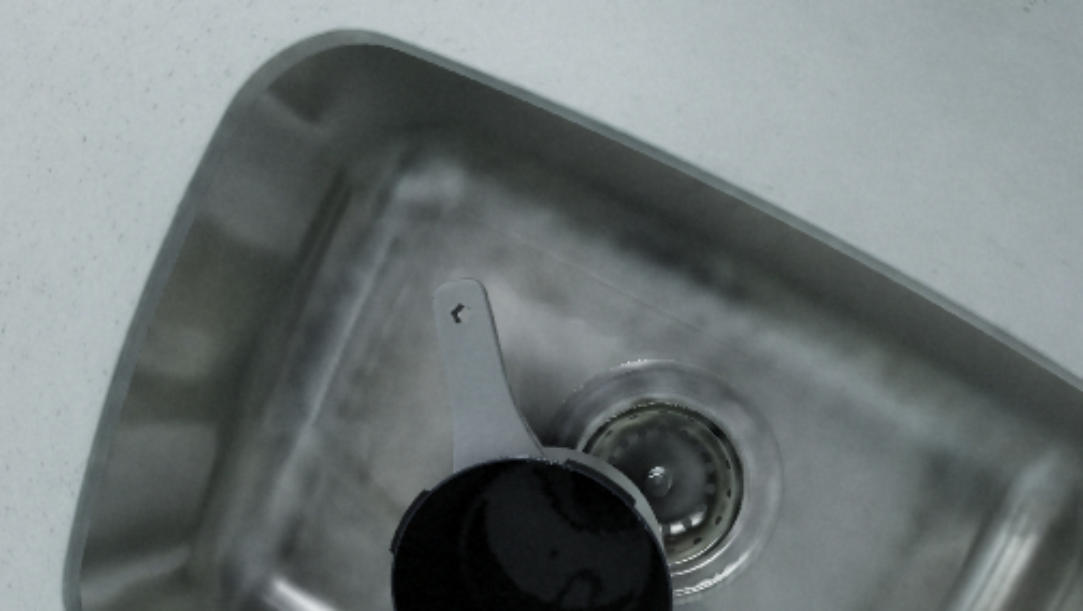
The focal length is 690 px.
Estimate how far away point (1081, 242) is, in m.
0.178
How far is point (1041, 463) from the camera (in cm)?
31.0
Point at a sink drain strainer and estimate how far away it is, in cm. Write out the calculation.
Pixel: (650, 463)
Endpoints: (629, 408), (724, 537)
Apparent size = sqrt((724 - 629)^2 + (537 - 408)^2) = 160 px
True size ≈ 8.0 cm
Depth = focal length * true size / apparent size = 690 * 8.0 / 160 = 34.5 cm
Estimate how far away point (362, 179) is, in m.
0.311
